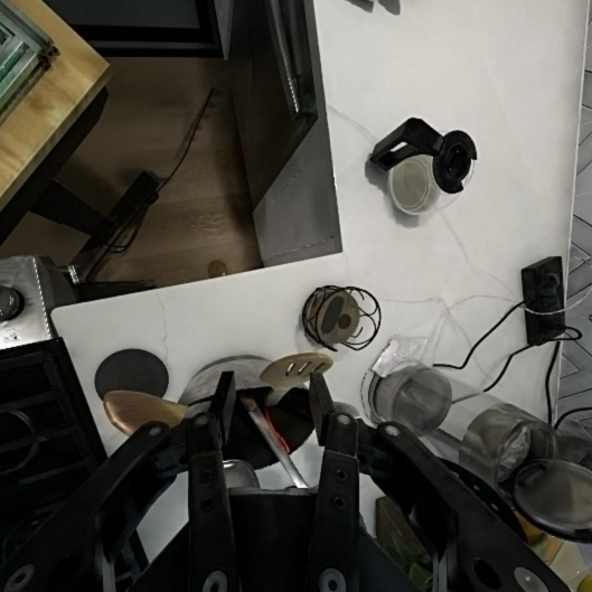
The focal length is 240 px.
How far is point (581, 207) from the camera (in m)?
0.588
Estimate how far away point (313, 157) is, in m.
0.528
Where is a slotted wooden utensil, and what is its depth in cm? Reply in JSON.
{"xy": [287, 382], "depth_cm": 25.5}
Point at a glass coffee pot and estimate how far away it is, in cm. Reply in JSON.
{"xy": [432, 166], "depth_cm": 38.3}
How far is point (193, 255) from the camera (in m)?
1.255
